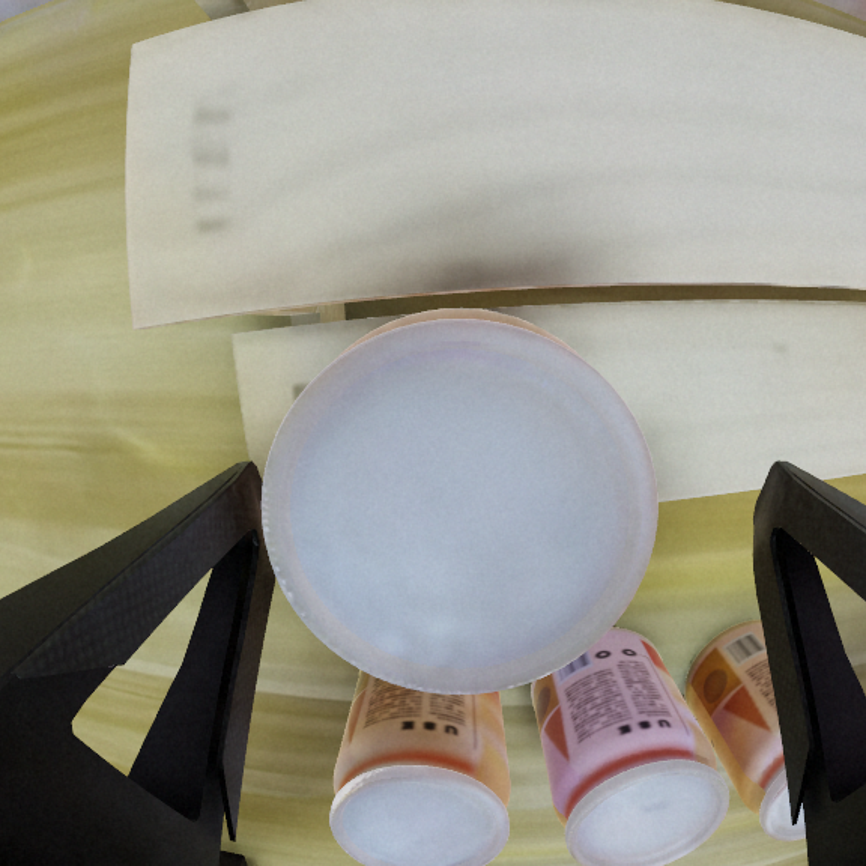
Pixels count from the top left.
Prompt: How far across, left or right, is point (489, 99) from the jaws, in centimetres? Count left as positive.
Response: +0.4

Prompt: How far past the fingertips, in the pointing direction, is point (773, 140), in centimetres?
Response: 5.0

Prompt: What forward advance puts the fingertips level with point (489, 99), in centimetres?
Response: 4.9

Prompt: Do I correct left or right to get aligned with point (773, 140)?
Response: right

